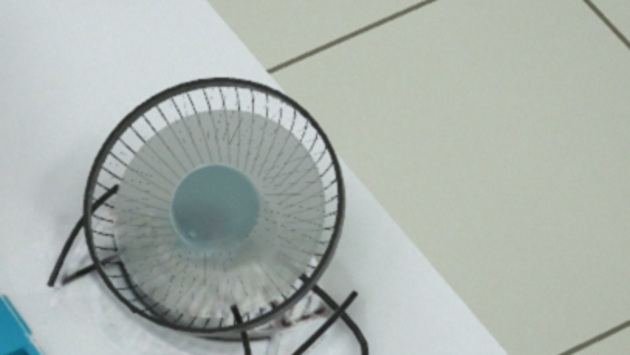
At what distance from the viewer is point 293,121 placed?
7.214 ft

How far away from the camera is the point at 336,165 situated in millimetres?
2162

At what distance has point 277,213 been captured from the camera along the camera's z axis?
214.6 cm

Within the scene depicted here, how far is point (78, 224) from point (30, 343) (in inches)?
3.39

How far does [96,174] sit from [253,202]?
0.313ft

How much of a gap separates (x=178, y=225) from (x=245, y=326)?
0.237ft

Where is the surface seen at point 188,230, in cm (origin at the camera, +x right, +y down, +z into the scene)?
(-7.2, 3.0, 216.6)

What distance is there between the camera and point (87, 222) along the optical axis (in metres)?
2.181

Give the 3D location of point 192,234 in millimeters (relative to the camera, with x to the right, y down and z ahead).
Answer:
(-69, 33, 2165)

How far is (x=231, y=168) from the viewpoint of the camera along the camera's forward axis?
217.4 cm

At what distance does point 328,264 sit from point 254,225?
5.0 cm

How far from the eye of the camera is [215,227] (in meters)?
2.163

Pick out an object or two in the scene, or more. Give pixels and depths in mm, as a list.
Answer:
- desk fan (214,194): 2169 mm

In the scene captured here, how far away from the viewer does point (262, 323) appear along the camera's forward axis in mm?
2149

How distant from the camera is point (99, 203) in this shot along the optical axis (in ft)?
7.346
